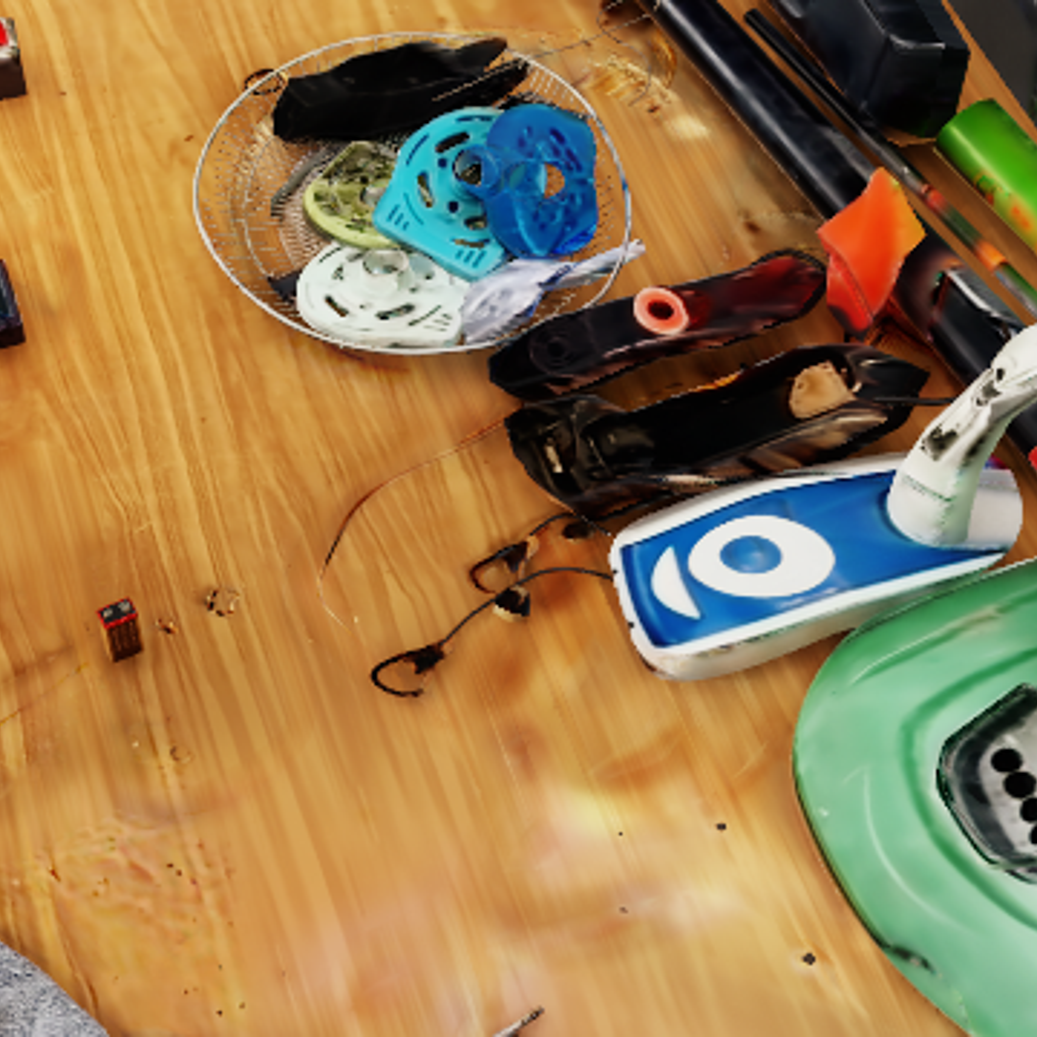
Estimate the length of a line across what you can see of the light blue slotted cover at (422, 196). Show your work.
True span: about 9.1 cm
Opposite edges: (380, 199), (501, 192)
Apparent span = sqrt((501 - 380)^2 + (199 - 192)^2) = 121 px
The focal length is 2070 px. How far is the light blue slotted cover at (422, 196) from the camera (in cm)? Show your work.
Depth = focal length * true span / apparent span = 2070 * 9.1 / 121 = 155.7 cm
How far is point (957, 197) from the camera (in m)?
1.63
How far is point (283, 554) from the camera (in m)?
1.44
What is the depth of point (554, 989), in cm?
123.4
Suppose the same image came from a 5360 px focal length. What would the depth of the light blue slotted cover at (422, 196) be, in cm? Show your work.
Depth = focal length * true span / apparent span = 5360 * 9.1 / 121 = 403.1 cm
